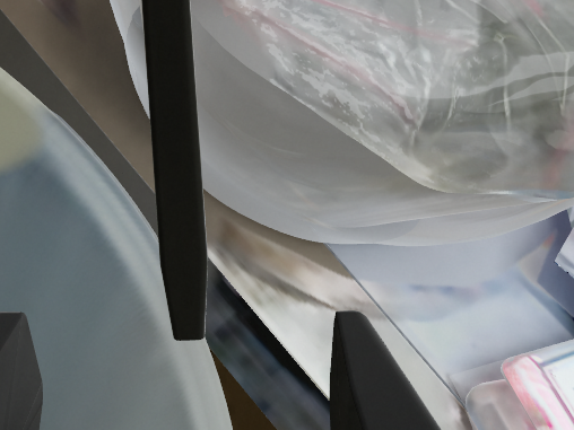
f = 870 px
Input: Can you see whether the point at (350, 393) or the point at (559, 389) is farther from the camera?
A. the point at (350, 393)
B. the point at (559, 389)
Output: B. the point at (559, 389)
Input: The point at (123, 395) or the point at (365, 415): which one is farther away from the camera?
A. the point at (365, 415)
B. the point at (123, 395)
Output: B. the point at (123, 395)
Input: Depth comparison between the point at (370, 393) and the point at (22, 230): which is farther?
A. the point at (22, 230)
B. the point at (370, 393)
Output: A. the point at (22, 230)
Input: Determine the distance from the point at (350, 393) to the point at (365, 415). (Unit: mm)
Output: 5mm.
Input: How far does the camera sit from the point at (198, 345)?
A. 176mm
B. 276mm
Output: B. 276mm
